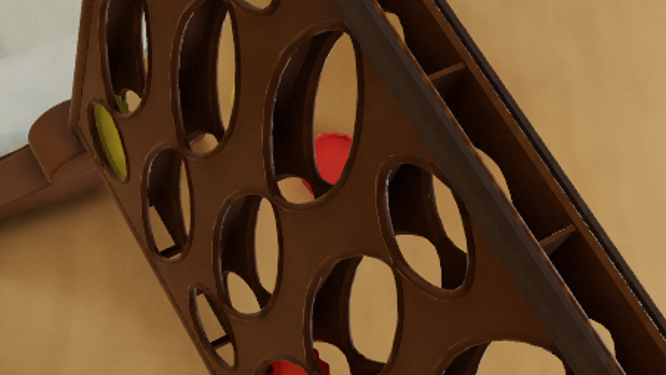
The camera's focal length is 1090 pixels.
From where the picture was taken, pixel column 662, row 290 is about 18.7 inches away.
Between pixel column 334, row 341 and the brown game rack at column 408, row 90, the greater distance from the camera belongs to pixel column 334, row 341.
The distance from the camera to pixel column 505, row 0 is 20.8 inches.
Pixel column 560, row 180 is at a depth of 7.3 inches.
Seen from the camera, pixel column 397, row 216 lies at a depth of 9.2 inches.
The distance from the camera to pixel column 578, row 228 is 7.2 inches.
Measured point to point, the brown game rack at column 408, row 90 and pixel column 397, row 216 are 2.0 inches apart.
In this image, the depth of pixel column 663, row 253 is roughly 19.1 inches.
